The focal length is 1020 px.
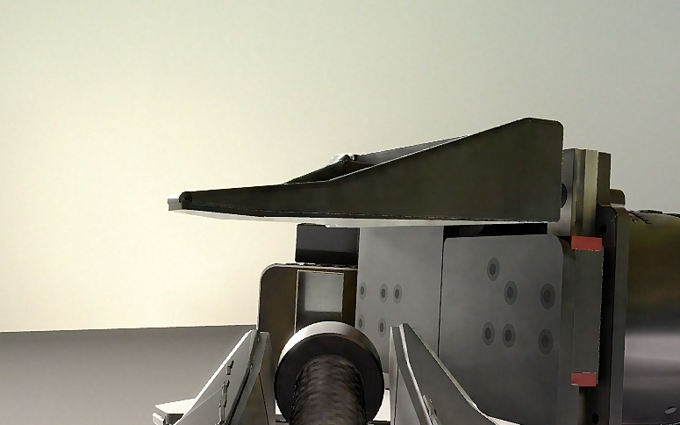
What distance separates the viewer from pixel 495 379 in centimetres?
22.9

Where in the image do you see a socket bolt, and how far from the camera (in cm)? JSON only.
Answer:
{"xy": [350, 381], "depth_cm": 13.4}

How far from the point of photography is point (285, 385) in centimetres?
14.5

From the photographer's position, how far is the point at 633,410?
0.255m

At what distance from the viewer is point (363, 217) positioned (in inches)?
7.54

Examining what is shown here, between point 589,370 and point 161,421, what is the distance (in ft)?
0.294

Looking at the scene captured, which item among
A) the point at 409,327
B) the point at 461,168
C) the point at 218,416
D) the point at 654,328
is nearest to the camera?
the point at 218,416

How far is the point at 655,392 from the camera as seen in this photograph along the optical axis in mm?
252

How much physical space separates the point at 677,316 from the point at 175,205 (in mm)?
131

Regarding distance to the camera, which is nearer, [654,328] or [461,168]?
[461,168]

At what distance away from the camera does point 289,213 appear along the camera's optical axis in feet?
0.610

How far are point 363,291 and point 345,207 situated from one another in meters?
0.108

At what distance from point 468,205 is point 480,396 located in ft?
0.183

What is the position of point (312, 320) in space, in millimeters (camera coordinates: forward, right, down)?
(337, -9, 35)

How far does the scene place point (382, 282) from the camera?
0.933ft

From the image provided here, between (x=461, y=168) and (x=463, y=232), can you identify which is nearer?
(x=461, y=168)

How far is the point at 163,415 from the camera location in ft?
0.585

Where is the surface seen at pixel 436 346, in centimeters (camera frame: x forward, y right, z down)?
(25.4, 2.4, 3.3)
